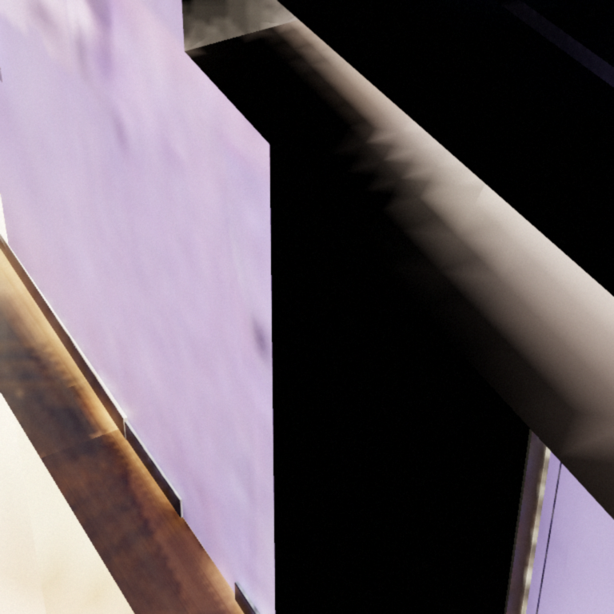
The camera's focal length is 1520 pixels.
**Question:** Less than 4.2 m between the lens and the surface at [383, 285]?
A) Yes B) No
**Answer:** A)

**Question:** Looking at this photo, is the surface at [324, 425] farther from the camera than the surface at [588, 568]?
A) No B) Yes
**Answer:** B)

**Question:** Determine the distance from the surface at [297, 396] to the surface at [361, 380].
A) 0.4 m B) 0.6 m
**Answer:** A)

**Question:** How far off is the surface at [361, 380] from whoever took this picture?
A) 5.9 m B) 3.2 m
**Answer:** B)

